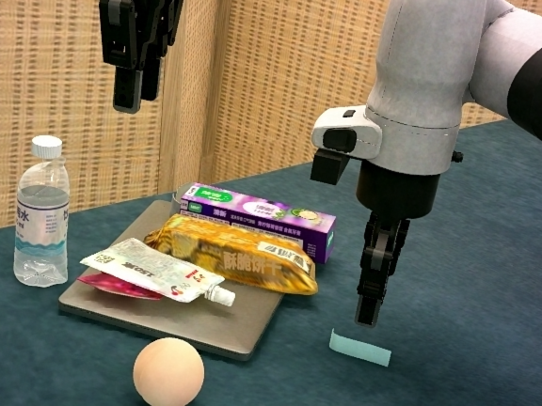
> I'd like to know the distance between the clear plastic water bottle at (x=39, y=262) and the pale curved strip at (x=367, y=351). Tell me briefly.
Roughly 35.6 cm.
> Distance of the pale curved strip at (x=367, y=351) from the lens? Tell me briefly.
It's 98.1 cm away.
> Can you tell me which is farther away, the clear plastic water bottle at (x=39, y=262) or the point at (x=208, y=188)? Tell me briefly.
The point at (x=208, y=188) is the farther one.
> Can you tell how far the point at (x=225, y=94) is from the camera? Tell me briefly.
Roughly 242.0 cm.
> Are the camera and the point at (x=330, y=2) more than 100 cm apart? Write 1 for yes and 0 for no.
1
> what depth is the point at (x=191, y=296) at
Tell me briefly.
Roughly 97.5 cm.
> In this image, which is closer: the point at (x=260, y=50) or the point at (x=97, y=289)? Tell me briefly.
the point at (x=97, y=289)
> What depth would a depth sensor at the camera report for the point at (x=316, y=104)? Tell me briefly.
The camera is 226.6 cm from the point at (x=316, y=104).
